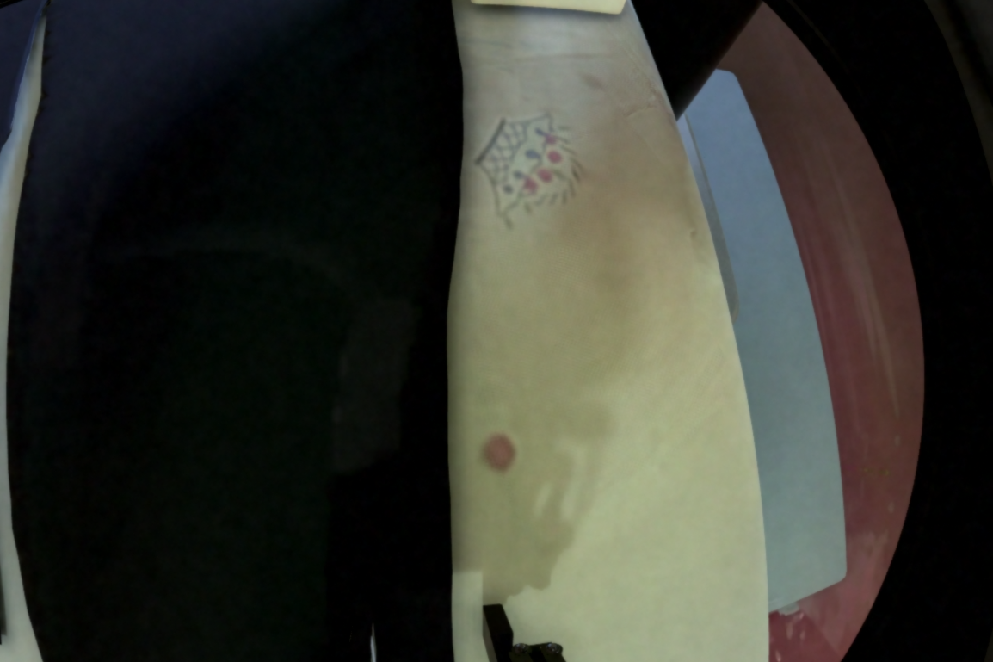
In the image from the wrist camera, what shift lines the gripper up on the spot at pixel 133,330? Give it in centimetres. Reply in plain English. To point right at the spot at pixel 133,330, I need to shift 12 cm left and 11 cm up.
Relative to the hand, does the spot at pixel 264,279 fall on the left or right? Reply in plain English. To grasp the spot at pixel 264,279, the jaws have to slide left.
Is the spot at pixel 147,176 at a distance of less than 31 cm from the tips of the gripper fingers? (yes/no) yes
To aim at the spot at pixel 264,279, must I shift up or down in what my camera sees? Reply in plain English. As shown by the wrist cam, the gripper reaches the spot at pixel 264,279 in aim by moving up.
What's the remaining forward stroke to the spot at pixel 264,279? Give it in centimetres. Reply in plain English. Projected onto the approach axis, the distance from the fingertips to the spot at pixel 264,279 comes to 5 cm.
